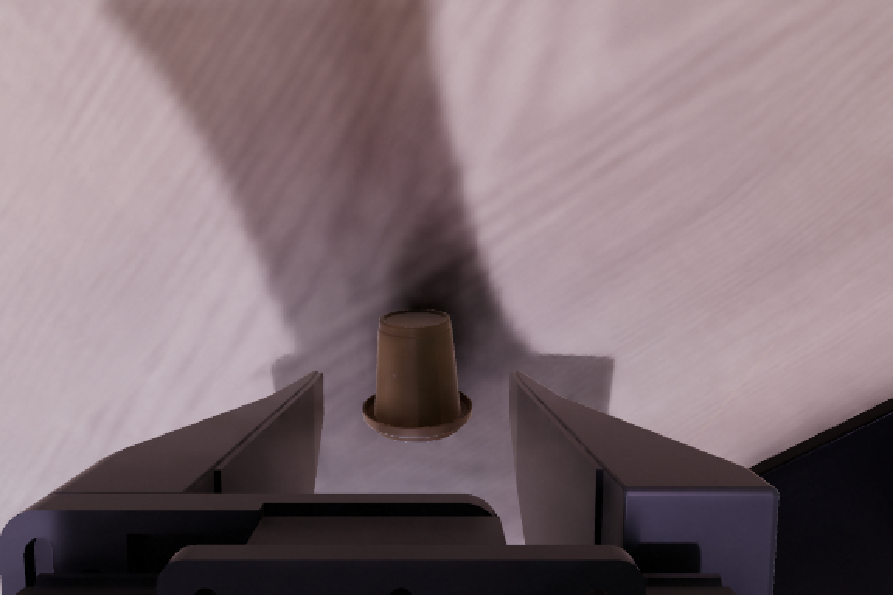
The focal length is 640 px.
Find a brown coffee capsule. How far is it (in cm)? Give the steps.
Pixel: (430, 395)
Endpoints: (416, 309), (416, 442)
Size in the image = 442 - 309 = 133 px
Physical size ≈ 3.8 cm
Depth = focal length * physical size / size in the image = 640 * 3.8 / 133 = 18.3 cm
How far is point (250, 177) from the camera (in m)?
0.166
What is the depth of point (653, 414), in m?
0.200
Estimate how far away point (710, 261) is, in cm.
17.5
